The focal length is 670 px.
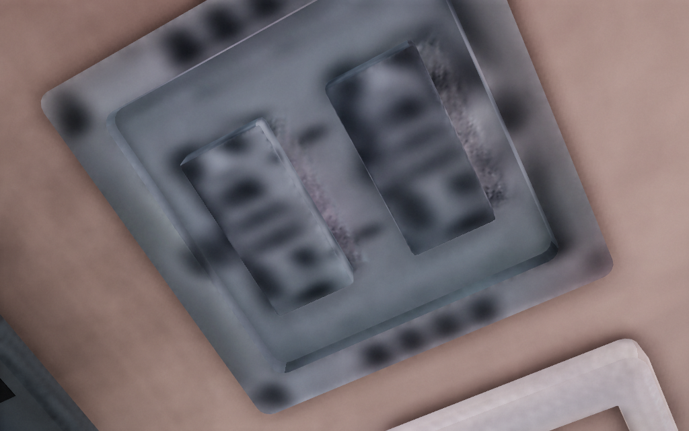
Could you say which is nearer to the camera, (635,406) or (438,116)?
(438,116)

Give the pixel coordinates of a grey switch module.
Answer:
[346, 218]

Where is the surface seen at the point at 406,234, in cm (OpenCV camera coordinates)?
(1.2, 0.4, 13.0)

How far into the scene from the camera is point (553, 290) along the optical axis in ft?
0.449

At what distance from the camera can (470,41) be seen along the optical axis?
117mm

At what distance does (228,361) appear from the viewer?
145 mm

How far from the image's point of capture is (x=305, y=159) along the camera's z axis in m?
0.129

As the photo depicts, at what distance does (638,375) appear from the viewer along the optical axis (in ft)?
0.507

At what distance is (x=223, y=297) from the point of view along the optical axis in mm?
139

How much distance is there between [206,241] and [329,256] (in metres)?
0.026

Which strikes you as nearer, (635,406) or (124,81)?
(124,81)

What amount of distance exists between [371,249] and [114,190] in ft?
0.170

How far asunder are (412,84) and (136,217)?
0.060 metres

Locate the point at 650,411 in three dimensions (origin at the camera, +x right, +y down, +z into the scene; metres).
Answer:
(0.073, 0.046, 0.158)

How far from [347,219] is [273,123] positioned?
0.080 ft

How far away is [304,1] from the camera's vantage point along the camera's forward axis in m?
0.114

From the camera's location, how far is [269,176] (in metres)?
0.125

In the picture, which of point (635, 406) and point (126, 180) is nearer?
point (126, 180)
